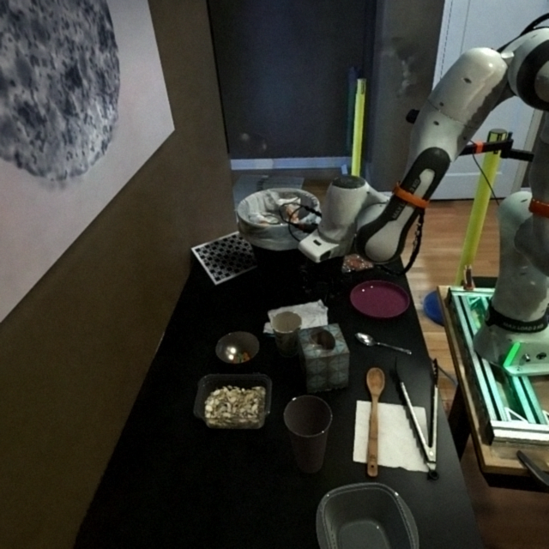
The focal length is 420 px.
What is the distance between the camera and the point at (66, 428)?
About 32.8 inches

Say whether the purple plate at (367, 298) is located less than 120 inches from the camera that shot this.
Yes

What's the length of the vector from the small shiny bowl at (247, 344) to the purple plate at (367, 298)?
About 17.4 inches

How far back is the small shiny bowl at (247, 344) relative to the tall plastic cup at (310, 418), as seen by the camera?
About 12.4 inches

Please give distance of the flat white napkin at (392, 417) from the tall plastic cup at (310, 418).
About 9.3 inches

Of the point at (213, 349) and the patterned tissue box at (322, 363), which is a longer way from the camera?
The point at (213, 349)

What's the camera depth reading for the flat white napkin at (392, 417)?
About 40.2 inches

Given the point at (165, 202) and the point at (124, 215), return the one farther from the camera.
The point at (165, 202)

